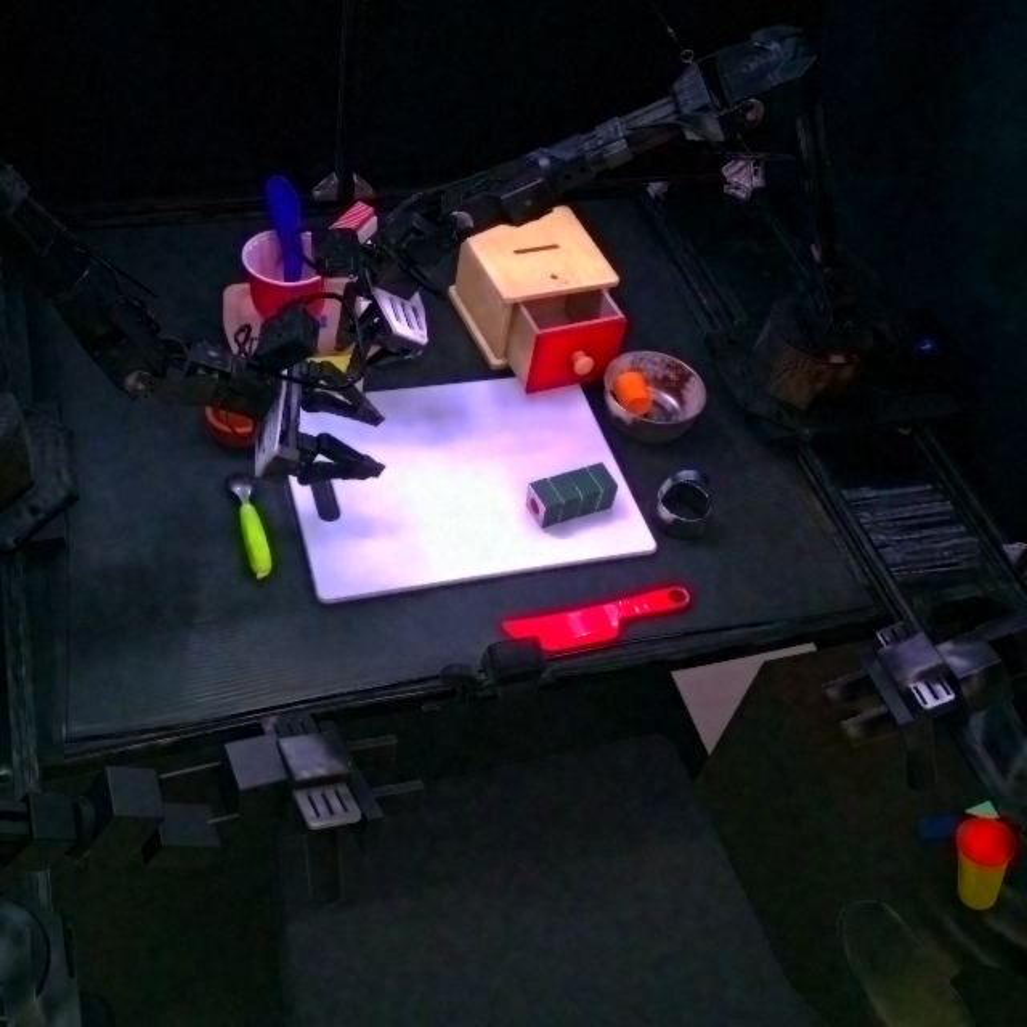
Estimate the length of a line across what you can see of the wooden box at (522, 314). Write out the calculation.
True size ≈ 18.5 cm
Opposite edges: (475, 342), (609, 265)
Size in pixels = √((609 - 475)² + (342 - 265)²) = 155 px
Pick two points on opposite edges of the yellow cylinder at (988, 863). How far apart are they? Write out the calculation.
True size ≈ 5.0 cm
Opposite edges: (958, 863), (1007, 863)
Size in pixels = 1007 - 958 = 49 px
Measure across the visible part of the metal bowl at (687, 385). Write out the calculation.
True size ≈ 12.1 cm
Opposite edges: (603, 397), (705, 397)
Size in pixels = 705 - 603 = 102 px
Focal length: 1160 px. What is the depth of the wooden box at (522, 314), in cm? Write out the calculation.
Distance = focal length · true size / size in pixels = 1160 · 18.5 / 155 = 138.5 cm
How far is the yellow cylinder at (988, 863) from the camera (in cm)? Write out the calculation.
Distance = focal length · true size / size in pixels = 1160 · 5.0 / 49 = 118.4 cm
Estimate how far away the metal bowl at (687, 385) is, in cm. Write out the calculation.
Distance = focal length · true size / size in pixels = 1160 · 12.1 / 102 = 137.6 cm
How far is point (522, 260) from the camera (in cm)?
134.9
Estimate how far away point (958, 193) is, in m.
1.380
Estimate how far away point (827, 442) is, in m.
1.396
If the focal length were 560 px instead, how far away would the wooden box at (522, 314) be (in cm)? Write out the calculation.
Distance = focal length · true size / size in pixels = 560 · 18.5 / 155 = 66.8 cm
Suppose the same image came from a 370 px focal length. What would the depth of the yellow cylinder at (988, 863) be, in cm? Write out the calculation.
Distance = focal length · true size / size in pixels = 370 · 5.0 / 49 = 37.8 cm
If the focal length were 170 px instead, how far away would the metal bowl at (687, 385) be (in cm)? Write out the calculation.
Distance = focal length · true size / size in pixels = 170 · 12.1 / 102 = 20.2 cm
